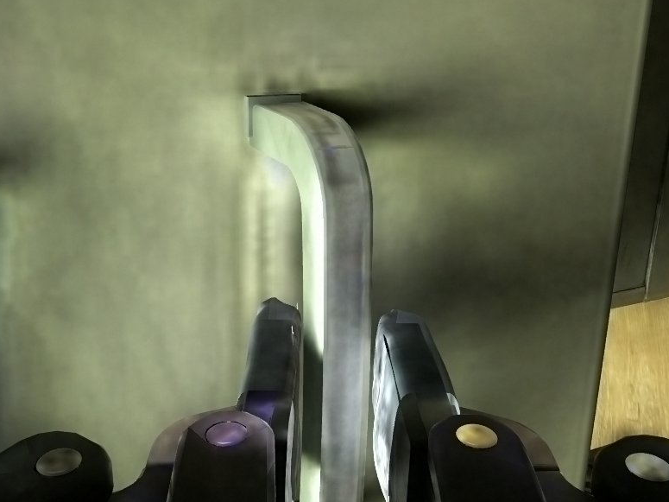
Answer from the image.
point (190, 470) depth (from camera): 3.3 inches
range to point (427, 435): 3.8 inches
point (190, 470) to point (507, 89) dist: 4.2 inches
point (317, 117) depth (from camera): 4.6 inches
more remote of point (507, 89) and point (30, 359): Point (507, 89)
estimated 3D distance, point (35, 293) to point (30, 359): 0.5 inches
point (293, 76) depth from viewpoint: 5.1 inches
